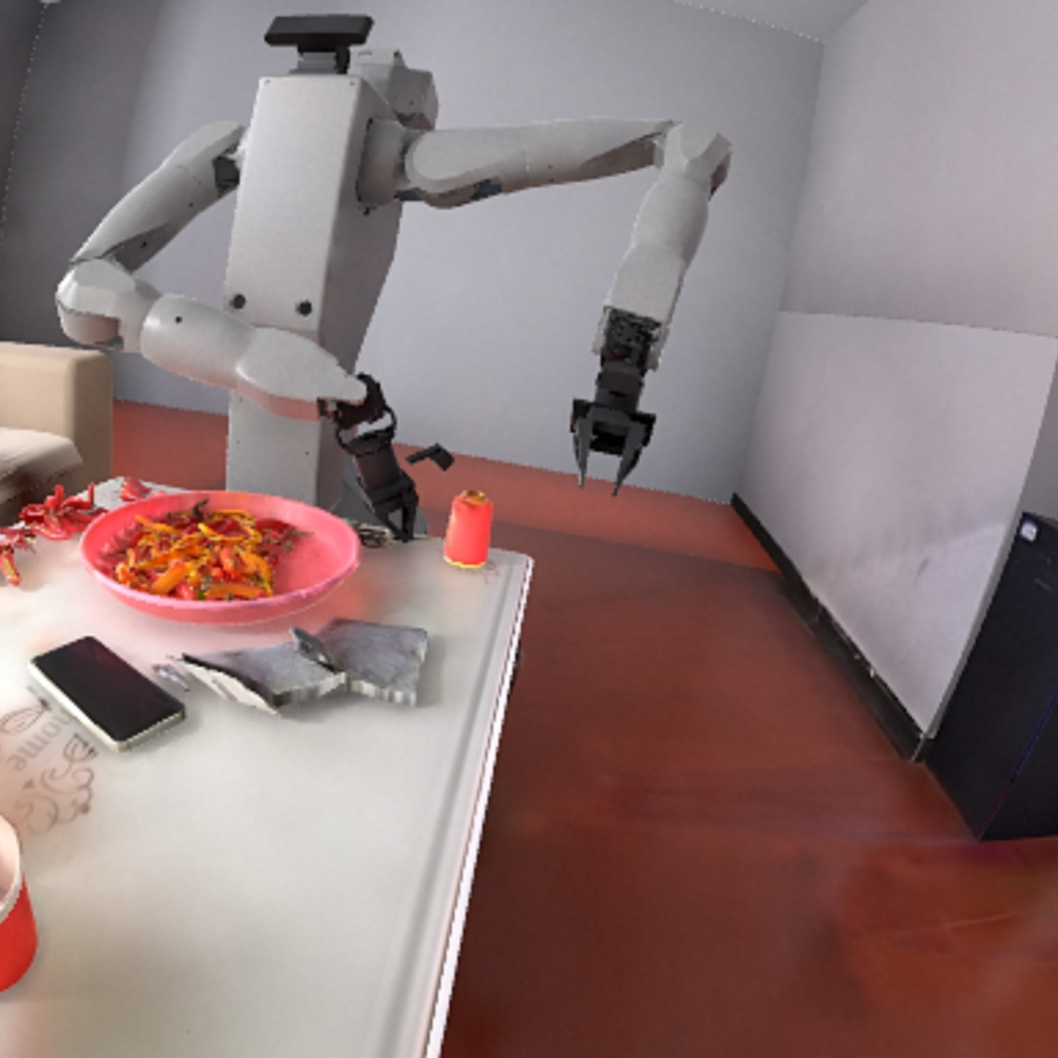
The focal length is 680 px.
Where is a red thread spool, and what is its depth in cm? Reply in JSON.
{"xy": [467, 527], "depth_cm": 93.8}
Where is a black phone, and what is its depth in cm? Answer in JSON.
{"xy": [114, 701], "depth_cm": 49.8}
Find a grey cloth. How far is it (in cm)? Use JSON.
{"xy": [373, 654], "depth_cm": 66.6}
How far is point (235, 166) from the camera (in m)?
1.006
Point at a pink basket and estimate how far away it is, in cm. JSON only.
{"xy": [315, 574], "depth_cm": 83.0}
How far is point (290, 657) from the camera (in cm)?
60.3
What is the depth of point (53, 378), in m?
1.380
